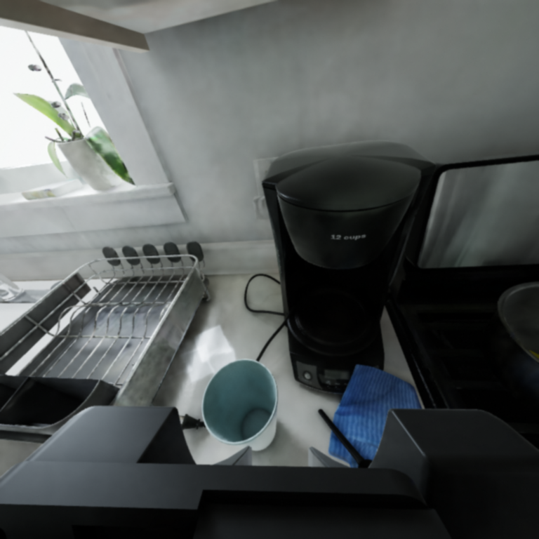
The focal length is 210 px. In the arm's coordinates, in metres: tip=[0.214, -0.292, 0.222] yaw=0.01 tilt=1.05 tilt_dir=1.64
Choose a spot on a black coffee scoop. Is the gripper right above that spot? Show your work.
Black coffee scoop: at (344, 442)
Where the gripper would land: (298, 492)
Gap right in the picture ≈ 0.067 m
Gap up in the picture ≈ 0.046 m
Picture right, in the arm's axes = (cos(yaw), sin(yaw)) = (cos(0.01), sin(0.01)) = (1.000, 0.010)
Picture up, in the arm's axes = (-sin(yaw), cos(yaw)) = (-0.010, 1.000)
Move = gap right × picture right + gap up × picture up = 0.067 × (1.000, 0.010) + 0.046 × (-0.010, 1.000) = (0.067, 0.047) m
Goal = tip + move = (0.214, -0.292) + (0.067, 0.047) = (0.281, -0.245) m
Distance to move = √(0.067² + 0.047²) = 0.082 m
Lined up (within 0.02 m)? 0.082 ≥ 0.02, so no
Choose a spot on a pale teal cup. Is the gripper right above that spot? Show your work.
Pale teal cup: at (229, 390)
Where the gripper would land: (298, 492)
Gap right in the picture ≈ -0.084 m
Gap up in the picture ≈ 0.093 m
Picture right, in the arm's axes = (cos(yaw), sin(yaw)) = (cos(0.01), sin(0.01)) = (1.000, 0.010)
Picture up, in the arm's axes = (-sin(yaw), cos(yaw)) = (-0.010, 1.000)
Move = gap right × picture right + gap up × picture up = -0.084 × (1.000, 0.010) + 0.093 × (-0.010, 1.000) = (-0.085, 0.092) m
Goal = tip + move = (0.214, -0.292) + (-0.085, 0.092) = (0.129, -0.200) m
Distance to move = √((-0.085)² + 0.092²) = 0.125 m
Lined up (within 0.02 m)? 0.125 ≥ 0.02, so no
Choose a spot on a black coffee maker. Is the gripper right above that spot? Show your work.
Black coffee maker: at (337, 296)
Where the gripper would land: (298, 492)
Gap right in the picture ≈ 0.107 m
Gap up in the picture ≈ 0.279 m
Picture right, in the arm's axes = (cos(yaw), sin(yaw)) = (cos(0.01), sin(0.01)) = (1.000, 0.010)
Picture up, in the arm's axes = (-sin(yaw), cos(yaw)) = (-0.010, 1.000)
Move = gap right × picture right + gap up × picture up = 0.107 × (1.000, 0.010) + 0.279 × (-0.010, 1.000) = (0.104, 0.280) m
Goal = tip + move = (0.214, -0.292) + (0.104, 0.280) = (0.318, -0.012) m
Distance to move = √(0.104² + 0.280²) = 0.299 m
Lined up (within 0.02 m)? 0.299 ≥ 0.02, so no
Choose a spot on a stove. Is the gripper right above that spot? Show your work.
Stove: at (422, 340)
Where the gripper would land: (298, 492)
Gap right in the picture ≈ 0.228 m
Gap up in the picture ≈ 0.181 m
Picture right, in the arm's axes = (cos(yaw), sin(yaw)) = (cos(0.01), sin(0.01)) = (1.000, 0.010)
Picture up, in the arm's axes = (-sin(yaw), cos(yaw)) = (-0.010, 1.000)
Move = gap right × picture right + gap up × picture up = 0.228 × (1.000, 0.010) + 0.181 × (-0.010, 1.000) = (0.226, 0.183) m
Goal = tip + move = (0.214, -0.292) + (0.226, 0.183) = (0.440, -0.109) m
Distance to move = √(0.226² + 0.183²) = 0.291 m
Lined up (within 0.02 m)? 0.291 ≥ 0.02, so no
